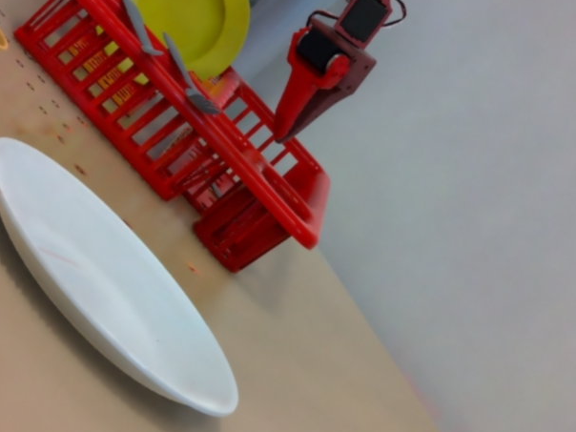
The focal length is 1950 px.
Q: The red dish rack at column 265, row 212 is how far from the camera in metres?
A: 1.39 metres.
Q: Pixel column 328, row 411 is how far from the camera in metres?
A: 1.35 metres.
Q: The grey cutlery at column 194, row 94 is how far from the camera in metres?
A: 1.34 metres.
Q: The grey utensil at column 131, row 10 is how far from the camera in metres?
A: 1.41 metres.
Q: Pixel column 565, row 380 is how far from the camera in metres?
A: 1.68 metres.
